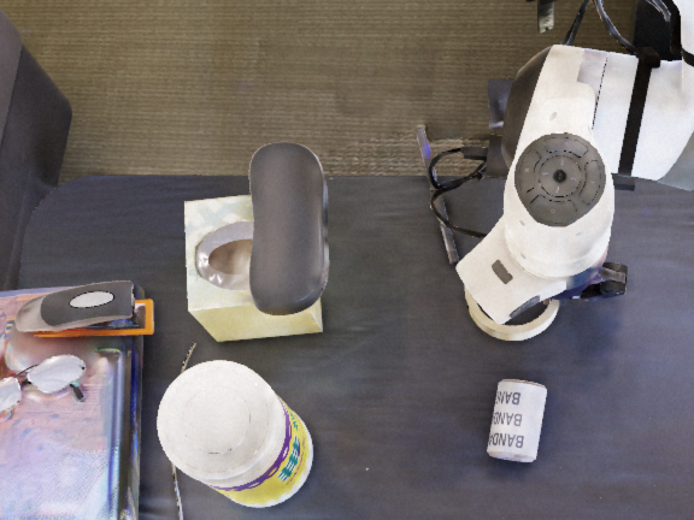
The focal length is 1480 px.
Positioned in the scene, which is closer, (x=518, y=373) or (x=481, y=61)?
(x=518, y=373)

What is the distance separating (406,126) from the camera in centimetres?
233.5

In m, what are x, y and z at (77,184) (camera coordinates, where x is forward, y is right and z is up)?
(1.589, -0.290, 0.081)

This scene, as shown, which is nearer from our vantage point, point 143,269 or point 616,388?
point 616,388

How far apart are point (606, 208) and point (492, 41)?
4.133 feet

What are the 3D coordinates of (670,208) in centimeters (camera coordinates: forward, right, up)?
(149.6, 32.5, 5.2)

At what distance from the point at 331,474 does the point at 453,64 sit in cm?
104.7

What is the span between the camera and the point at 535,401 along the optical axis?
142.0 centimetres

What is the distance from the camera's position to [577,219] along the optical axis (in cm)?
112.2

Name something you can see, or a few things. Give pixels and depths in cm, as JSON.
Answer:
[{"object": "wipes canister", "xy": [269, 443], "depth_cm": 127.2}, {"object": "dark grey case", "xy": [304, 275], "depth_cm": 134.8}, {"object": "glasses", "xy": [58, 377], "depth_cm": 145.9}, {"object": "bandage roll", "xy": [518, 417], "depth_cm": 141.3}]

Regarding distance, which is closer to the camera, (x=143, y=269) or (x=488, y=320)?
(x=488, y=320)

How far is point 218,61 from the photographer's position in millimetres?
2409

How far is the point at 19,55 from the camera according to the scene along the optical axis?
7.001 feet

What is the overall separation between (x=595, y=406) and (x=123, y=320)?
18.67 inches

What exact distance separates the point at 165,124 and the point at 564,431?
113.8cm

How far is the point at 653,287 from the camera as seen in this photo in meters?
1.48

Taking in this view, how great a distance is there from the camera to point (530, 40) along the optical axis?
92.45 inches

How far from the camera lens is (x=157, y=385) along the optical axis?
1.51 metres
